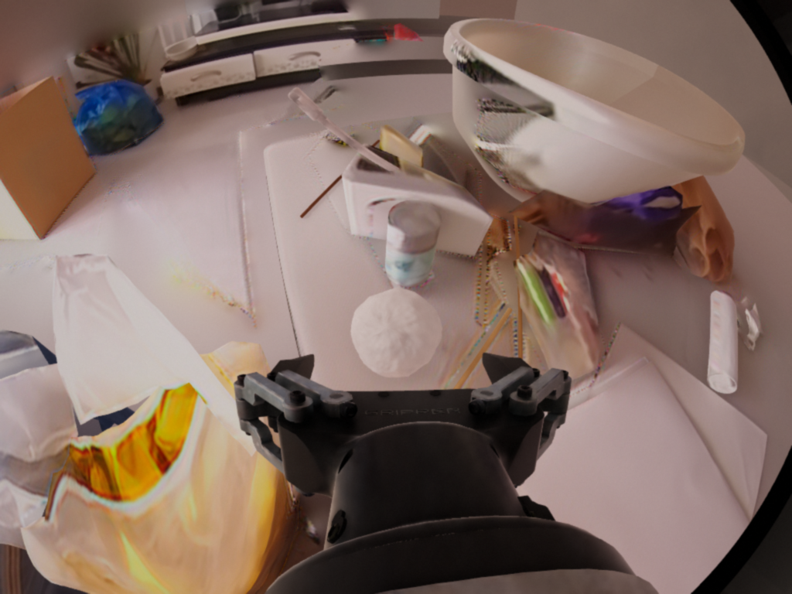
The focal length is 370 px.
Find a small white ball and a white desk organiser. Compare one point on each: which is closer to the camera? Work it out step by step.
Small white ball: at (379, 324), depth ≈ 25.6 cm
White desk organiser: at (370, 180), depth ≈ 33.4 cm
Depths: 25.6 < 33.4
Answer: small white ball
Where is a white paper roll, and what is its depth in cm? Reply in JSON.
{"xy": [723, 332], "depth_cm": 29.9}
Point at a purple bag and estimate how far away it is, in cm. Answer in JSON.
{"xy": [587, 224], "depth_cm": 36.5}
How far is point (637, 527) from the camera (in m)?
0.21
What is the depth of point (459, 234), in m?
0.35
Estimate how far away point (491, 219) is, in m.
0.31
